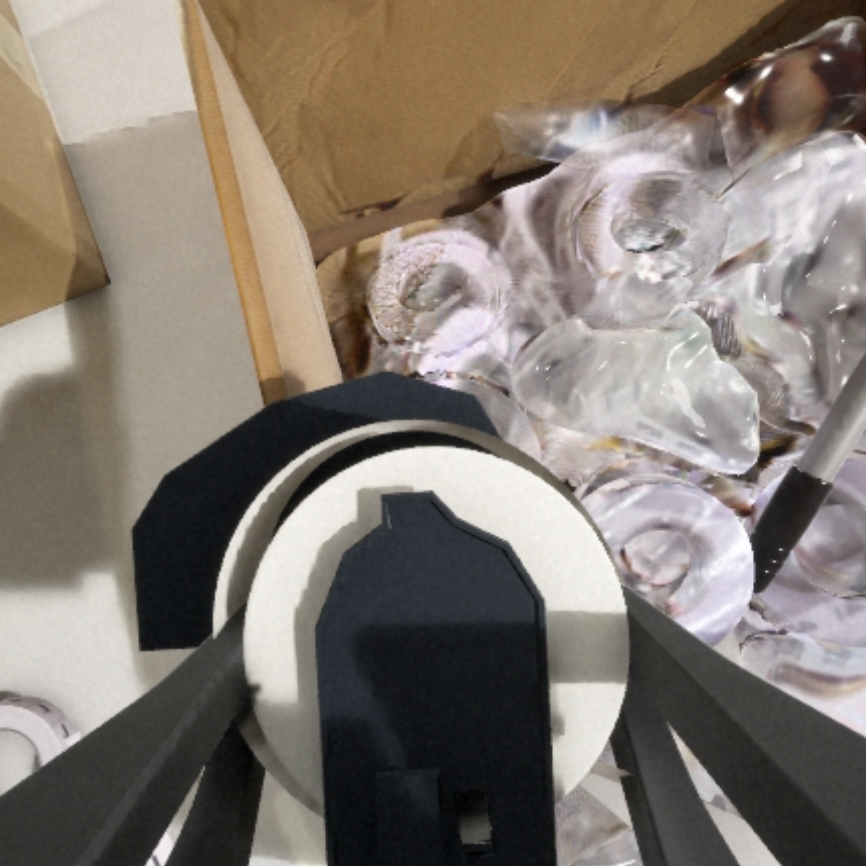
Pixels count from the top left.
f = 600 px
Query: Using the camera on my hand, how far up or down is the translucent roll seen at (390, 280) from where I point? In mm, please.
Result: Up 11 millimeters.
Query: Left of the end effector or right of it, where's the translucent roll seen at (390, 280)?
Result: Left.
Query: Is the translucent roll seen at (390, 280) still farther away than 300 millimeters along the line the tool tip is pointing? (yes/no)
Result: No.
